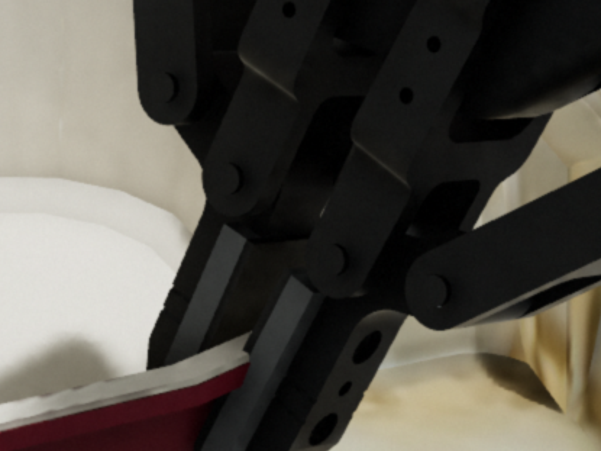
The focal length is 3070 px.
the surface at (139,222) camera distance (mm): 609
range to the surface at (594,358) (mm): 831
camera proximity the surface at (109,432) vs the surface at (598,316): surface at (109,432)
the surface at (445,448) camera distance (mm): 826
the surface at (510,431)–the surface at (598,316) distance (mm): 40
